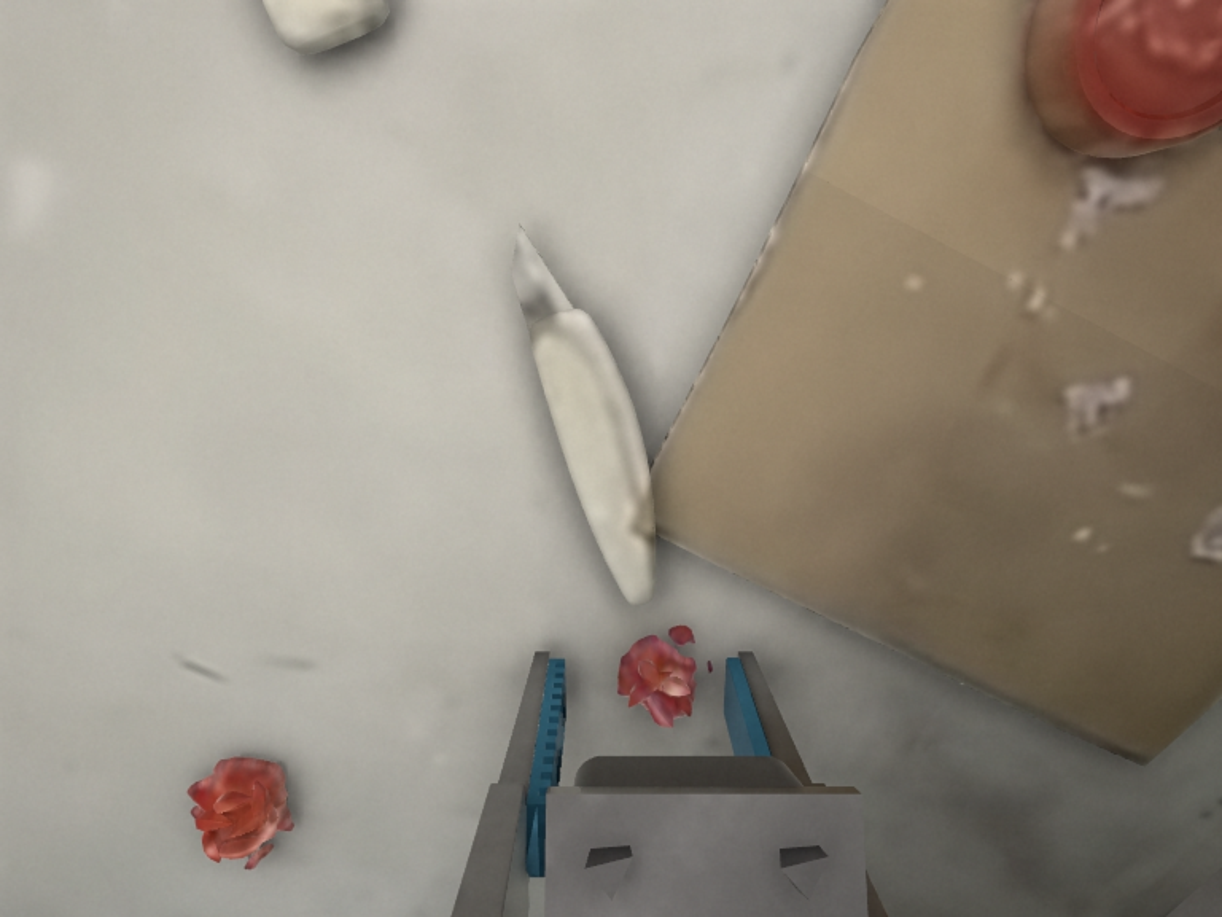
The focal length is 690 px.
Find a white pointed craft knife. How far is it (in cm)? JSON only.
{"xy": [629, 540], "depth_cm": 14.8}
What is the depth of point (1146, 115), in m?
0.12
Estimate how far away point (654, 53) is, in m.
0.13
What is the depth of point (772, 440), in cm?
15.0
